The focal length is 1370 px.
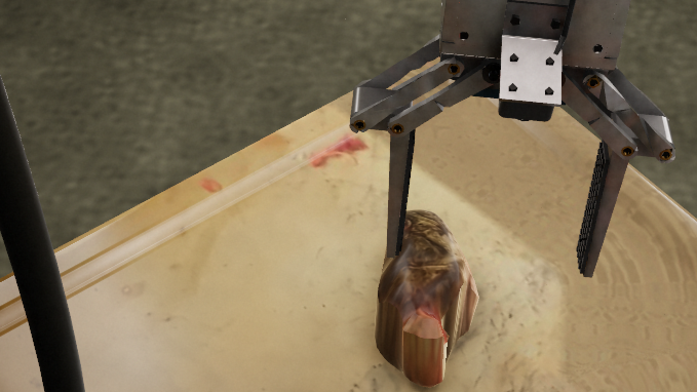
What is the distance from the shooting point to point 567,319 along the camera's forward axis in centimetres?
94.1

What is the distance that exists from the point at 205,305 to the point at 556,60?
16.56 inches

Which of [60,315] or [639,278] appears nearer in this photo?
[60,315]

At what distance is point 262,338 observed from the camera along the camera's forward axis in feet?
3.08

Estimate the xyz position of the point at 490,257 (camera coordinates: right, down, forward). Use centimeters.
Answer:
(10.1, 4.4, 98.0)

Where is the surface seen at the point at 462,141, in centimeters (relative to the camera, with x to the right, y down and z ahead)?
(8.8, -4.2, 105.8)

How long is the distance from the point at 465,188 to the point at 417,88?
15.16 inches

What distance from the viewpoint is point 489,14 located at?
61.4cm

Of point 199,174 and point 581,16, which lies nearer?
point 581,16

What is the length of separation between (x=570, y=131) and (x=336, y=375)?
27.8 centimetres

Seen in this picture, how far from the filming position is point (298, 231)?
1002 mm

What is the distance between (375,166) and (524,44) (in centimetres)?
43.4

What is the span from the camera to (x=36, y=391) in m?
0.92

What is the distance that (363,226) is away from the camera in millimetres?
1003

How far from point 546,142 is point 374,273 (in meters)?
0.18

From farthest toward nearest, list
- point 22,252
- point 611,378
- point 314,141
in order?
point 314,141 > point 611,378 > point 22,252

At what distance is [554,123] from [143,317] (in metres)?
0.35

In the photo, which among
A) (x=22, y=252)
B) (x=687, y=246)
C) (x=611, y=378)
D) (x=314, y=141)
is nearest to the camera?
(x=22, y=252)

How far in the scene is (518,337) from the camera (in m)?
0.93

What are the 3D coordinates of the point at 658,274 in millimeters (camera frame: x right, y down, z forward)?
(218, 55, 965)

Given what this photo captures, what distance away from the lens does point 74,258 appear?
98.2 cm

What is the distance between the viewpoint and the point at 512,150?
41.32 inches

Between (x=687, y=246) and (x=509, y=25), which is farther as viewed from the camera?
(x=687, y=246)
